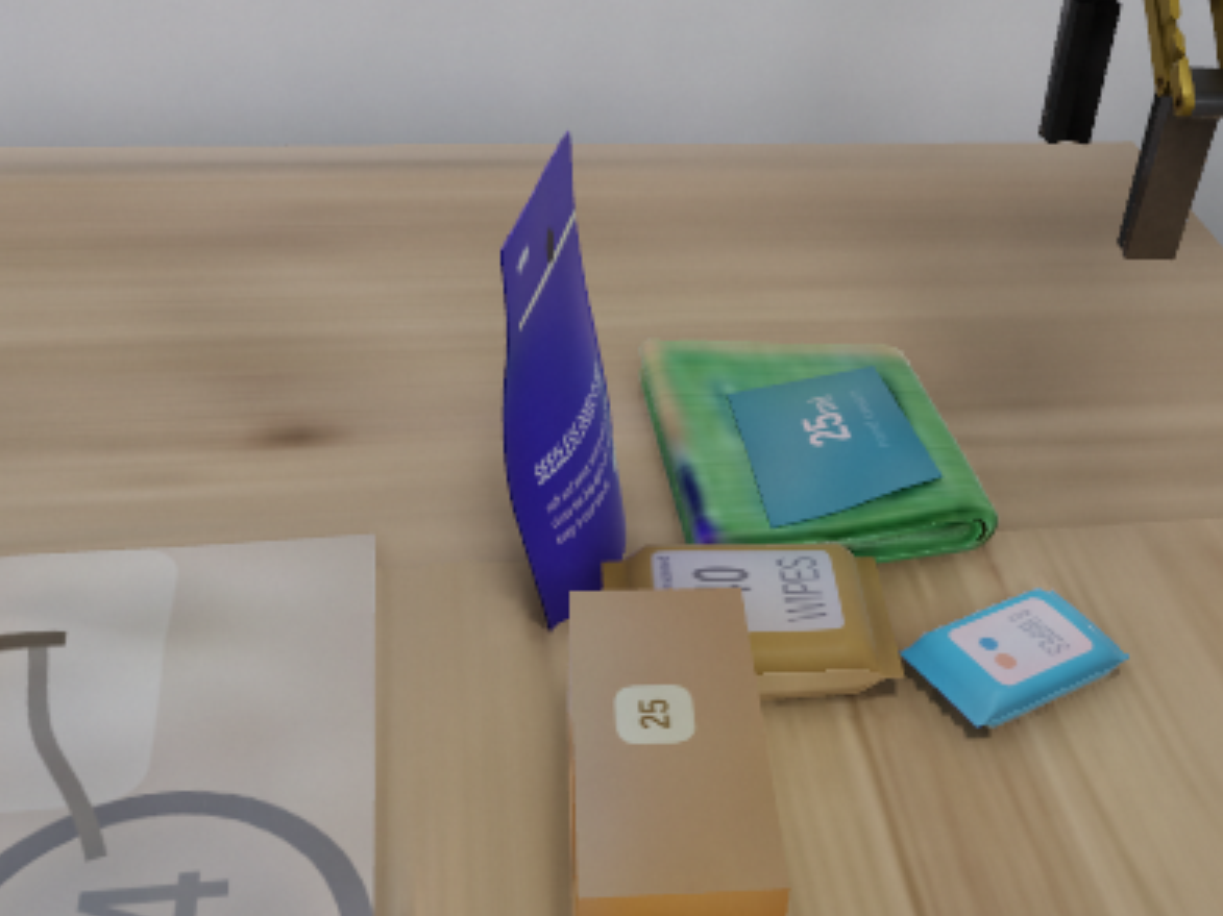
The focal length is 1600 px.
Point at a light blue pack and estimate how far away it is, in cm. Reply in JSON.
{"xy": [974, 667], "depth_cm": 70.1}
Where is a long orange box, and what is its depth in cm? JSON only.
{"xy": [667, 667], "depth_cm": 60.7}
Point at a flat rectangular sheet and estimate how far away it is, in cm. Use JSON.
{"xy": [182, 770], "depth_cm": 64.5}
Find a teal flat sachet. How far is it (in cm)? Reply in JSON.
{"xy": [830, 445], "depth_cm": 81.4}
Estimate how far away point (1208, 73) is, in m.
0.598
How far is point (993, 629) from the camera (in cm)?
72.5
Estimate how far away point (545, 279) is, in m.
0.700
